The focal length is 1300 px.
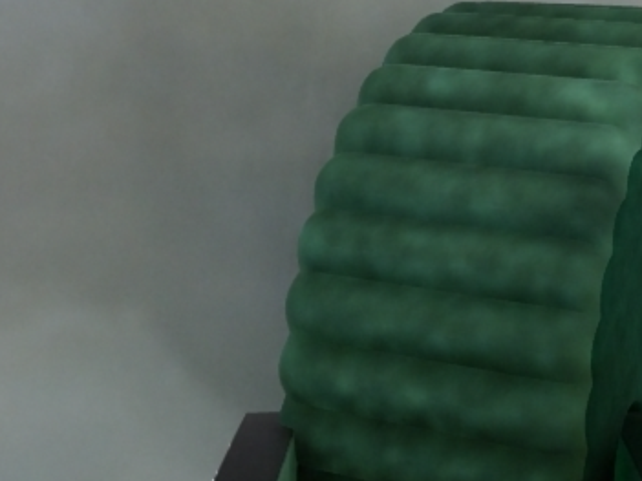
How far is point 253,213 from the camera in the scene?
23.8 cm

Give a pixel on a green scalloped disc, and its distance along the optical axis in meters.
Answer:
(469, 176), 0.156 meters

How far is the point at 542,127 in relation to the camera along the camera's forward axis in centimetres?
15.6

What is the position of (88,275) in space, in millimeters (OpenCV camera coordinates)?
(-40, 6, 232)

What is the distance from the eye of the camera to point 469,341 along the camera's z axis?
15.0 cm

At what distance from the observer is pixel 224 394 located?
9.60 inches

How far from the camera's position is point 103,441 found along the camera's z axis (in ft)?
0.784

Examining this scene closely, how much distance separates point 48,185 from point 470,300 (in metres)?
0.100

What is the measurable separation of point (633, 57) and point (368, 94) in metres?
0.035

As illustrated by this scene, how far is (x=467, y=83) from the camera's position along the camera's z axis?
0.544 ft

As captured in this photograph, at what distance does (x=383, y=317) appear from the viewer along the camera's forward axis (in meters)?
0.156

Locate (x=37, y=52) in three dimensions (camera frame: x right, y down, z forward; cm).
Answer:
(-4.8, -3.2, 22.2)

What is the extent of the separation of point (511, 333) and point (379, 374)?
0.71 inches

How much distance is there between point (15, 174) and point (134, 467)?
0.188ft

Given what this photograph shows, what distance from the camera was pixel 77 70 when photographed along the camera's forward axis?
225mm
